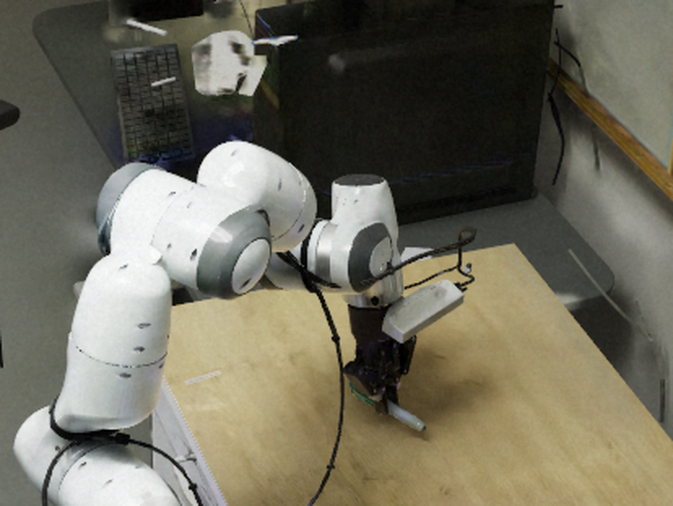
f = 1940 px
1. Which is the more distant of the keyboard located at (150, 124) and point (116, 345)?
the keyboard located at (150, 124)
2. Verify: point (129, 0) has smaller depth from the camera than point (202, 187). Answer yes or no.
no
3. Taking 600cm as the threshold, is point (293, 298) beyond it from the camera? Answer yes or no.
no
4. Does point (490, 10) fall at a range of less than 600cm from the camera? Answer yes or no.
yes
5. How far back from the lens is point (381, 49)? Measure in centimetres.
331cm
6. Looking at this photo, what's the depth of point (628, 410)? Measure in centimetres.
283cm
